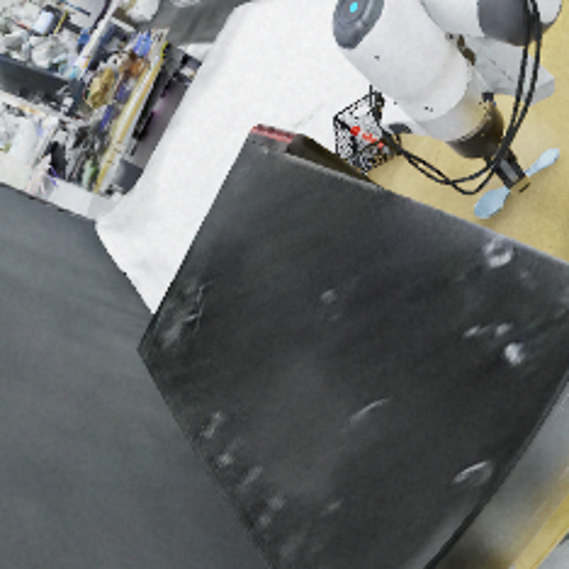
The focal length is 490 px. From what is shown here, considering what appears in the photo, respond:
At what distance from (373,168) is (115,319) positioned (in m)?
0.62

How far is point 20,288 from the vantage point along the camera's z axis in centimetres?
89.1

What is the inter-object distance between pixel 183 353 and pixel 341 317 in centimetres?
23.2

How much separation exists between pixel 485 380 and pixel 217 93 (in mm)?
1309

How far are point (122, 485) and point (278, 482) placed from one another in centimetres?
27.8

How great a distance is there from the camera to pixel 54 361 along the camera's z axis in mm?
739

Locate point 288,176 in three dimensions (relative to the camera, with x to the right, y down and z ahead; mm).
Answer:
(5, -115, 518)

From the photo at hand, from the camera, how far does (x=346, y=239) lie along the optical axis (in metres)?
0.43

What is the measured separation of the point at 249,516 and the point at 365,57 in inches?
16.10

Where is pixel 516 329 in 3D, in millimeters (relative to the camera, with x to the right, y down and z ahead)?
(148, 31, 291)

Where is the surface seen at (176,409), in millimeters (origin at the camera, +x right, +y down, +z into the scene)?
(-119, 143, 536)

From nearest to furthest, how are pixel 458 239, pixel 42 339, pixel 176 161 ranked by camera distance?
pixel 458 239 < pixel 42 339 < pixel 176 161

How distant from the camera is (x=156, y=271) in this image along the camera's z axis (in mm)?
1231

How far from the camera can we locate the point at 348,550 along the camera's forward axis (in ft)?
1.06

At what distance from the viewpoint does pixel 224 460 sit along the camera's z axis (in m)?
0.45

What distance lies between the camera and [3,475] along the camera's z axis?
45.8 centimetres

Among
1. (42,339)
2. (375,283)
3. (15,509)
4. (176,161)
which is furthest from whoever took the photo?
(176,161)

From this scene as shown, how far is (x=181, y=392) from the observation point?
540 millimetres

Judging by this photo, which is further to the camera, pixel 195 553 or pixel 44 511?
pixel 195 553

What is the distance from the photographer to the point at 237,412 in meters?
0.46

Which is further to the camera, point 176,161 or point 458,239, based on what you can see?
point 176,161

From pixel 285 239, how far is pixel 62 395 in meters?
0.43

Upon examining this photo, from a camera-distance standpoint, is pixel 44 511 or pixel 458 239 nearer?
pixel 458 239
